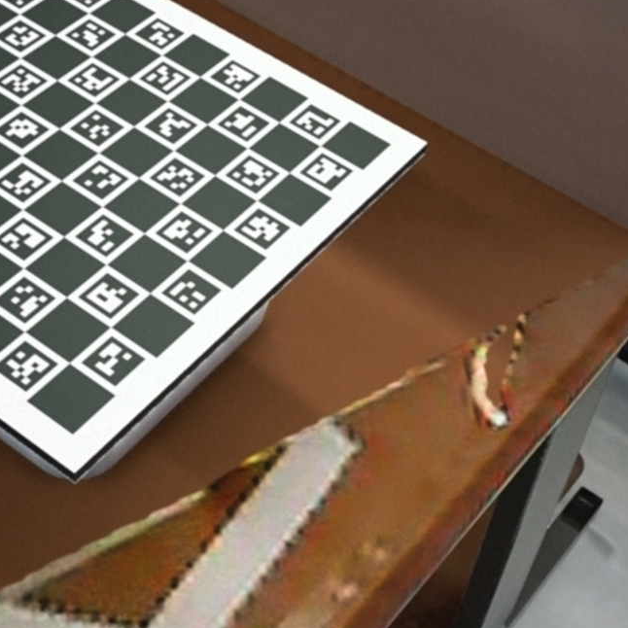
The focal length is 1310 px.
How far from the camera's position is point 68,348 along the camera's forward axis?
1.412 feet

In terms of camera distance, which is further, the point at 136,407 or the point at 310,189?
the point at 310,189

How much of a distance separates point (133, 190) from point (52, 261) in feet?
0.149

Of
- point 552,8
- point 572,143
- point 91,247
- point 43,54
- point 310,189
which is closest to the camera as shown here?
point 91,247

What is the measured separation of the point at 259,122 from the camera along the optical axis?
511mm

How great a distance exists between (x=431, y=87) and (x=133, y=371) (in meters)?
0.338

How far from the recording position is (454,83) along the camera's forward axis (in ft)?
2.284

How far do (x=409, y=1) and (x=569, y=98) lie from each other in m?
0.099

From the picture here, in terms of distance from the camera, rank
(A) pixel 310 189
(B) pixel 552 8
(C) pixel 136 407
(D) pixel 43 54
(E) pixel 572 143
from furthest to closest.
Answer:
(E) pixel 572 143, (B) pixel 552 8, (D) pixel 43 54, (A) pixel 310 189, (C) pixel 136 407

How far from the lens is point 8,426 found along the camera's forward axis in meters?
0.410

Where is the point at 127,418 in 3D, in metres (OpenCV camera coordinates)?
(-0.059, 0.033, 0.415)

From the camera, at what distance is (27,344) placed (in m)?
0.430

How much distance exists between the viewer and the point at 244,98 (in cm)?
51.9

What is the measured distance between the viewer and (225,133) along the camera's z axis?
1.657 feet

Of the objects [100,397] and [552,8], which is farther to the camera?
[552,8]

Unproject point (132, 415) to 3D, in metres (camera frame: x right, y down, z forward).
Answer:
(-0.058, 0.032, 0.416)

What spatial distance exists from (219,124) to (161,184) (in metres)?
0.040

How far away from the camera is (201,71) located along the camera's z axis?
0.527 metres

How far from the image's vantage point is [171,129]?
0.503 m

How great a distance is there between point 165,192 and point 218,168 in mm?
24

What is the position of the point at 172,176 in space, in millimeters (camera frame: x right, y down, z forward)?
(-53, -51, 487)

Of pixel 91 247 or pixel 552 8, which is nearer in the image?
pixel 91 247

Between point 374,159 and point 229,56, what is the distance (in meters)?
0.080
